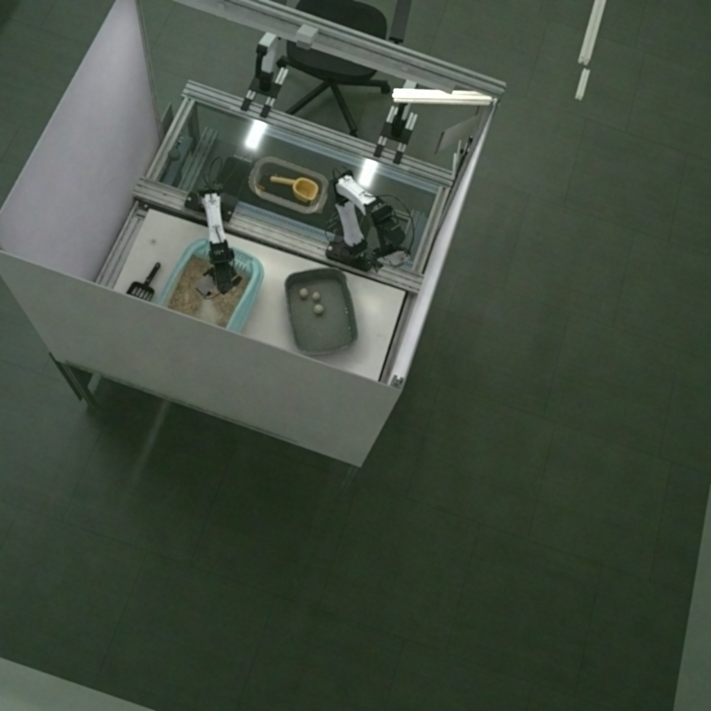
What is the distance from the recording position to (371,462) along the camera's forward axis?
4.035 metres

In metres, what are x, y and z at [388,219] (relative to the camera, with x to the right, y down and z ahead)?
(0.118, -0.487, 3.051)

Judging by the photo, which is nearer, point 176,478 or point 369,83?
point 176,478

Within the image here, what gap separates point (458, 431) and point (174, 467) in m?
1.353

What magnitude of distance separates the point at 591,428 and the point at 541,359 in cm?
41.9

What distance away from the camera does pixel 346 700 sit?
12.040ft

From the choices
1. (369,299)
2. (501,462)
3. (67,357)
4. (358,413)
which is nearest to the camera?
(358,413)

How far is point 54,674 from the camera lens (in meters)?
3.579

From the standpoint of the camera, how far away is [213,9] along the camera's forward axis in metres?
2.750

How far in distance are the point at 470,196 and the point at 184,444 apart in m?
1.990

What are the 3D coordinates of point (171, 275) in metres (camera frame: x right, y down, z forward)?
(-0.713, -0.309, 3.321)

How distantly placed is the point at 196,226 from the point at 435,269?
116.1 centimetres

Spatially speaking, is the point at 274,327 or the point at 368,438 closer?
the point at 368,438

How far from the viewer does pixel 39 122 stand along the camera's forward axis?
14.595 feet

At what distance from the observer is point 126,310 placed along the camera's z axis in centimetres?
251.3

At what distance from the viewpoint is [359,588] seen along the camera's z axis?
12.578ft

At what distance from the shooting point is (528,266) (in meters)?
4.481
